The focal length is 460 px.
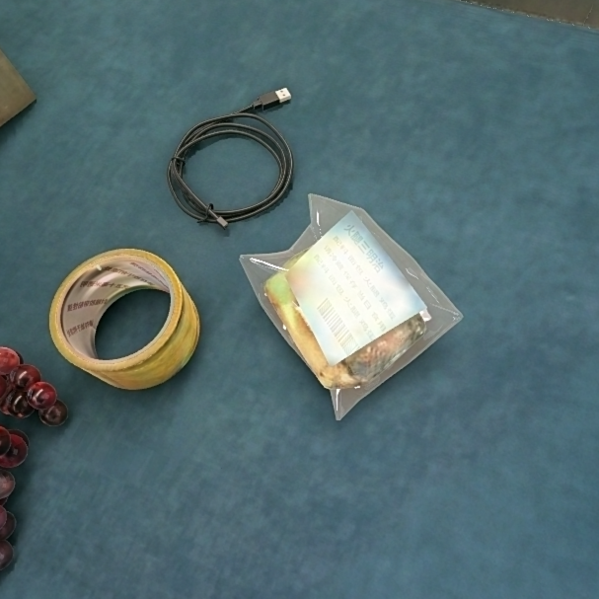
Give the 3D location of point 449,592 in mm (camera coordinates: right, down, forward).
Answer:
(93, 182, 281)

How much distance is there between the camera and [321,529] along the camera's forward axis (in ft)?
0.978

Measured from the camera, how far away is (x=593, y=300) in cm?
35.6

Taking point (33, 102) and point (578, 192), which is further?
point (33, 102)

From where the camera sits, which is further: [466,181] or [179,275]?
[466,181]

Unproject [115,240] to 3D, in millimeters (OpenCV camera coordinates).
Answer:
(-159, -51, 395)

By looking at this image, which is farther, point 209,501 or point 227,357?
point 227,357

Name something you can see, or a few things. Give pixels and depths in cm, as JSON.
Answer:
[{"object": "yellow tape", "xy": [87, 289], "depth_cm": 33.6}, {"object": "black cable", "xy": [263, 102], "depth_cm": 44.2}, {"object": "clear bag", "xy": [376, 331], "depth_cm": 30.3}]

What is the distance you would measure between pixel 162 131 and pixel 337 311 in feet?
0.885

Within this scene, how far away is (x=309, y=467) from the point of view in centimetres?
31.4

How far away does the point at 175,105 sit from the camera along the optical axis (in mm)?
456

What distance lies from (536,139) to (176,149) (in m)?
0.330

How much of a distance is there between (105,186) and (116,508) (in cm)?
27.6

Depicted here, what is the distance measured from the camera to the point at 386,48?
47.7 centimetres

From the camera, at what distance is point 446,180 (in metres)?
0.407

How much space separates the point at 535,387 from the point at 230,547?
24.0cm

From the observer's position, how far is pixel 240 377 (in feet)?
1.120

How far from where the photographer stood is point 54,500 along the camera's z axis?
1.020 feet
